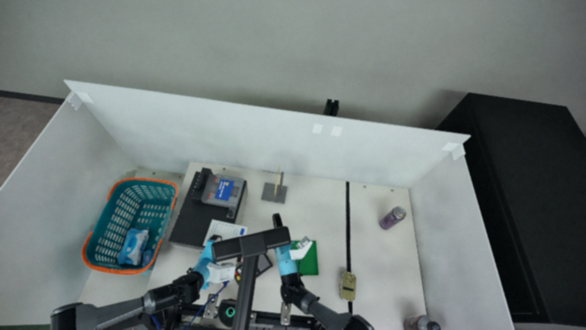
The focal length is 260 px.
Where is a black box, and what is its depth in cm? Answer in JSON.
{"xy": [200, 214], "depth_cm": 100.3}
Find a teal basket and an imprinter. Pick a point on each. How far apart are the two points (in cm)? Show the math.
Teal basket: pixel (155, 224), depth: about 123.5 cm
Imprinter: pixel (206, 195), depth: about 103.0 cm
Offset across the image: about 35.2 cm
Depth offset = 123.5 - 103.0 = 20.5 cm
Straight-line distance = sqrt(offset across the image^2 + depth offset^2) = sqrt(35.2^2 + 20.5^2) = 40.7 cm
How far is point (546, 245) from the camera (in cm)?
100.5
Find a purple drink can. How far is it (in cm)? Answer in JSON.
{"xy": [397, 216], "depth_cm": 105.7}
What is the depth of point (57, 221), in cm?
90.8
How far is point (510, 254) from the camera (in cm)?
103.8
